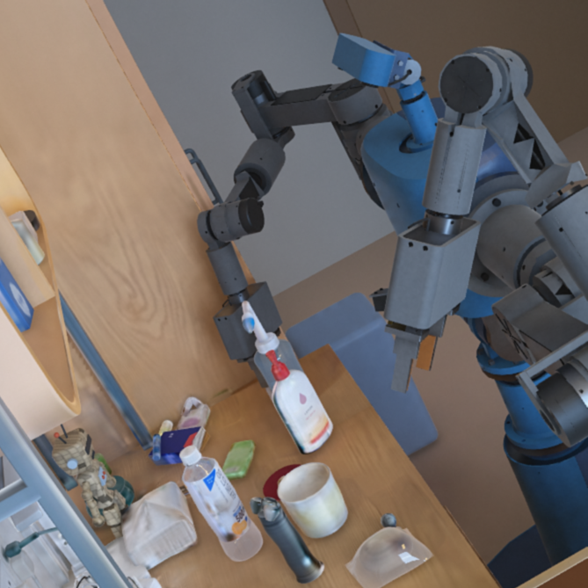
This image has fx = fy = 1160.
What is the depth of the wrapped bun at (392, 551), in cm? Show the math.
Real size ~ 10.1 cm
Edge pixels: (354, 577), (414, 537)
Size in pixels = sqrt((414 - 354)**2 + (577 - 537)**2) = 72 px
Distance from the camera = focal length * real size / size in pixels = 1160 * 10.1 / 72 = 162.7 cm
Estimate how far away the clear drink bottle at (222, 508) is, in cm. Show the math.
Real size ~ 6.0 cm
Edge pixels: (205, 519), (239, 498)
Size in pixels = sqrt((239 - 205)**2 + (519 - 498)**2) = 40 px
Distance from the camera = focal length * real size / size in pixels = 1160 * 6.0 / 40 = 174.0 cm
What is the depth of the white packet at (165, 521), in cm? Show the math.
Real size ~ 12.4 cm
Edge pixels: (124, 543), (188, 509)
Size in pixels = sqrt((188 - 124)**2 + (543 - 509)**2) = 72 px
Distance from the camera = focal length * real size / size in pixels = 1160 * 12.4 / 72 = 199.8 cm
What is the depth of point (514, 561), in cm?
220.2
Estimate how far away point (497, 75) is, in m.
1.07
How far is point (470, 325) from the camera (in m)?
1.75
